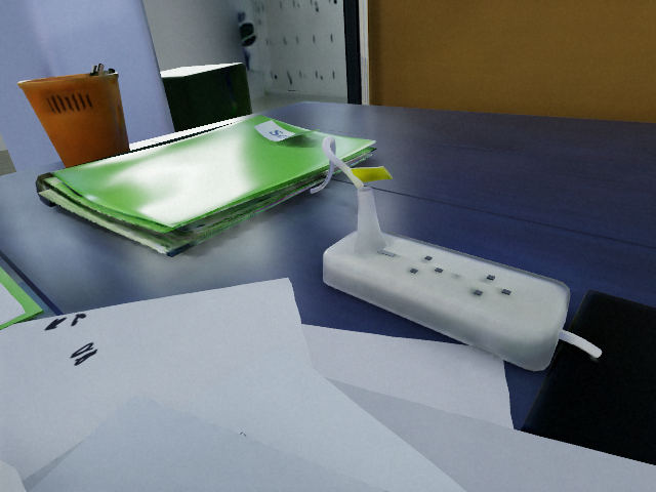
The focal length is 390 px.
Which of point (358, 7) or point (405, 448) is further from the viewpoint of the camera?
point (358, 7)

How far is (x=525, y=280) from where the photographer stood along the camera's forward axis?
0.225m

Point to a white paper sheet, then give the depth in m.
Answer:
(322, 425), 0.173 m

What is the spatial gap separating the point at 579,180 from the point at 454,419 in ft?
1.131

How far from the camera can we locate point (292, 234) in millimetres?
345

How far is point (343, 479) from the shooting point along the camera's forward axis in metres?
0.151

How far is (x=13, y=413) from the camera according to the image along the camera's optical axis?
7.58 inches

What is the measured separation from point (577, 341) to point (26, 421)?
273mm

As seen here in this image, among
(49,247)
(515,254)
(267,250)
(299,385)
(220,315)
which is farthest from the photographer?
(49,247)

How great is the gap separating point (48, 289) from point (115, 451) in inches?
7.05

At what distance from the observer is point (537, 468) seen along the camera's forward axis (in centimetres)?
14.9

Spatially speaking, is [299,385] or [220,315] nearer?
[299,385]

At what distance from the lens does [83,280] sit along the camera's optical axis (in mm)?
300

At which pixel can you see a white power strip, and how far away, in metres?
[448, 299], 0.214 metres

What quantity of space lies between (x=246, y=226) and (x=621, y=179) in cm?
38.2

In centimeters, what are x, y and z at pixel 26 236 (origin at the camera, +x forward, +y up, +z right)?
(38.1, 0.9, -29.4)

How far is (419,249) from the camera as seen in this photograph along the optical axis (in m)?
0.264

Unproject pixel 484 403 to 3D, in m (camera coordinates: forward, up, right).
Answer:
(0.178, -0.072, 0.071)

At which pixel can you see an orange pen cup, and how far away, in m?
[67,120], 0.502 m

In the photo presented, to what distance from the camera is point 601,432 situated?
161mm
